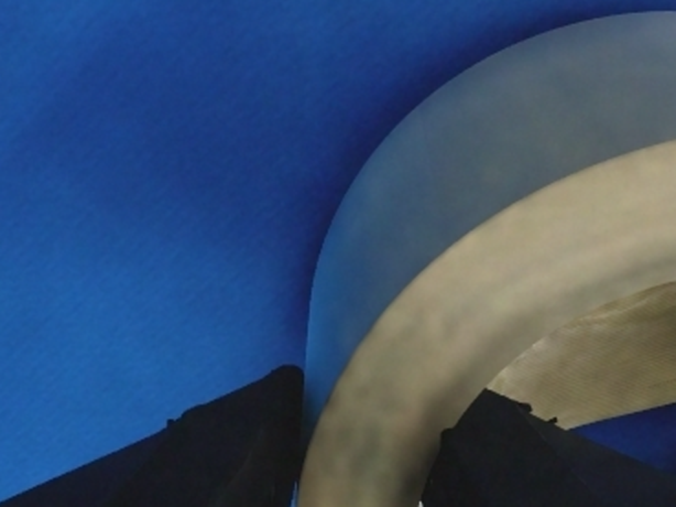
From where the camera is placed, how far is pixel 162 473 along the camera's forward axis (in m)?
0.107

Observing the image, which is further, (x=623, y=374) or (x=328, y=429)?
(x=623, y=374)

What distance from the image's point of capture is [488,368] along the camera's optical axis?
0.117 metres

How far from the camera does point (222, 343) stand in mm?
188

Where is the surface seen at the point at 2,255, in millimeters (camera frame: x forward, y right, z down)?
(182, -60, 0)

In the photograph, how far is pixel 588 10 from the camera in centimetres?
15.9

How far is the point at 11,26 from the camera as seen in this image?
16.3 centimetres

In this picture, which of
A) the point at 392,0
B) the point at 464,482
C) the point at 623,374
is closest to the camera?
the point at 464,482

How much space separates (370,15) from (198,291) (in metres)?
0.058

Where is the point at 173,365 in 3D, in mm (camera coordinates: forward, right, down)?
(191, -31, 21)

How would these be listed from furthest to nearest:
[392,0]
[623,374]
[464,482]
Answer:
[623,374]
[392,0]
[464,482]

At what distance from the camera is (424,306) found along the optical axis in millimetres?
113

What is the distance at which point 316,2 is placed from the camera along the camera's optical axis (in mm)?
160

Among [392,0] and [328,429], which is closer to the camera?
[328,429]

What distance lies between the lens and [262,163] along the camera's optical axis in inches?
6.79

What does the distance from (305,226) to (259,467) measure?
0.062 meters

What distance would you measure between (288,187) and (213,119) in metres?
0.017

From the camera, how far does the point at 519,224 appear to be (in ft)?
0.358

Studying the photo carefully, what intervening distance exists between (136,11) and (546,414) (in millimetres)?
103

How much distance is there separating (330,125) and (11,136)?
5.3 cm

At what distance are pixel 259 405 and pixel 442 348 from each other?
0.103 ft

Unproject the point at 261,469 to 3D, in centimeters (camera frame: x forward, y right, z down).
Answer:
(12.5, -1.0, 2.7)

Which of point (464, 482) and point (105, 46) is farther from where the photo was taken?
point (105, 46)
